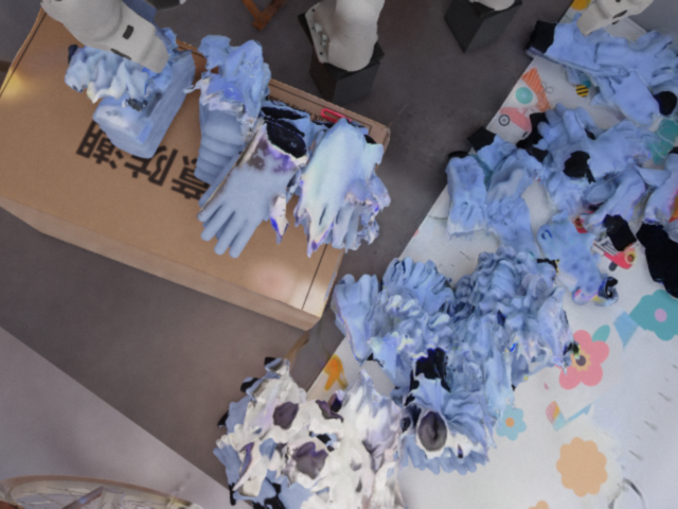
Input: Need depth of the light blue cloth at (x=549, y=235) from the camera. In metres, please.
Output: About 1.83 metres
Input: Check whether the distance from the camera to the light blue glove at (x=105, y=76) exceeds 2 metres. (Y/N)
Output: N
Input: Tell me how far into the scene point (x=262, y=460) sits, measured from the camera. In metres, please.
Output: About 1.46 metres
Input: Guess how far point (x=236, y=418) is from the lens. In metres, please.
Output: About 1.59 metres
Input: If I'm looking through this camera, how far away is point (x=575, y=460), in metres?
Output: About 1.76 metres
